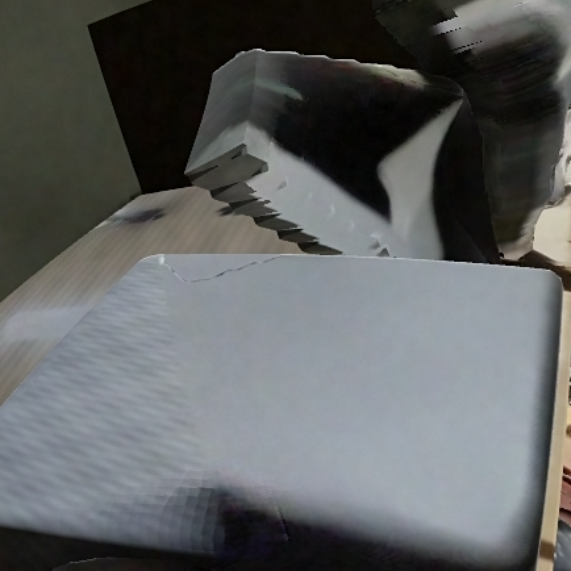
> What's the straight distance from the grey sheet-metal scrap near <474, 173> over to the surface at <61, 149>? A rough figure will do. Don't use digits.
Ninety-one centimetres
> What is the depth value of the large grey container near <366, 483>? A rough figure will do. Don't use digits.
Fifteen centimetres
> Estimate depth: the surface at <108, 107>. A rough figure will do. Don't use digits.
One hundred sixteen centimetres
> Is the distance from the camera to the surface at <565, 146> smaller than the distance from the camera to the grey sheet-metal scrap near <474, 173>?
No
> I need to know which is nearer the camera, the surface at <11, 478> or the surface at <453, 96>.
The surface at <11, 478>
